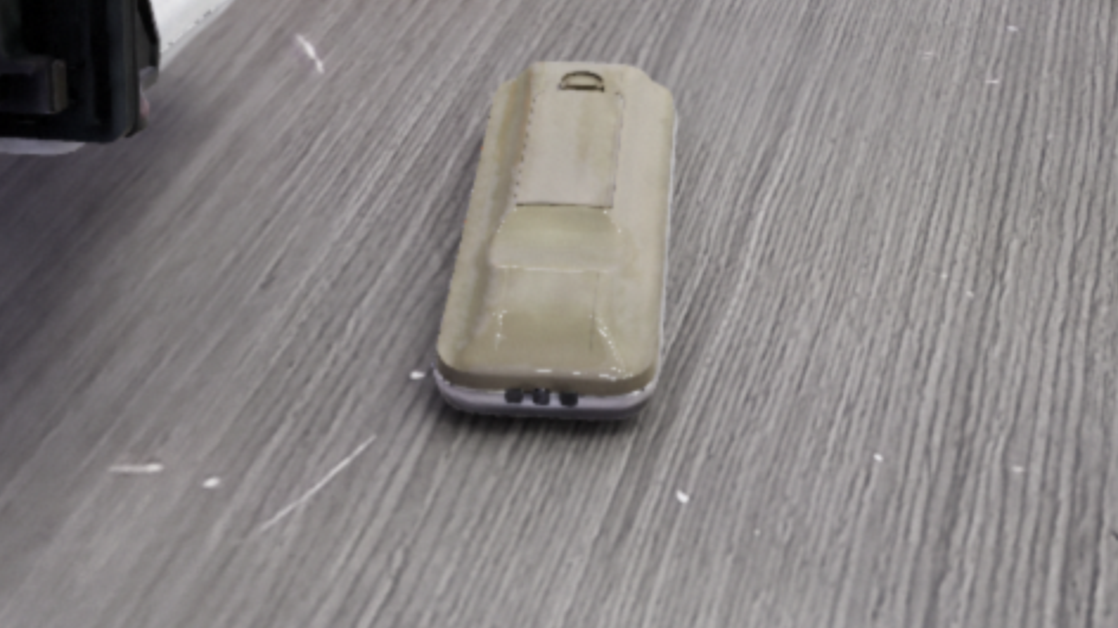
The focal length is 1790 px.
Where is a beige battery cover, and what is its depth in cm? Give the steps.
Pixel: (564, 124)
Edges: (526, 140), (617, 151)
Size in pixels = √((617 − 526)² + (151 − 140)²) = 92 px
Physical size ≈ 2.4 cm
Depth = focal length × physical size ÷ size in pixels = 1790 × 2.4 ÷ 92 = 46.7 cm
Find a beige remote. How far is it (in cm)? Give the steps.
Pixel: (543, 278)
Edges: (462, 233), (667, 247)
Size in pixels = √((667 − 462)² + (247 − 233)²) = 205 px
Physical size ≈ 5.1 cm
Depth = focal length × physical size ÷ size in pixels = 1790 × 5.1 ÷ 205 = 44.5 cm
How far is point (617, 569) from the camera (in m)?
0.37
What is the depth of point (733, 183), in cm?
48.3
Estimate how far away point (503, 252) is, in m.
0.42
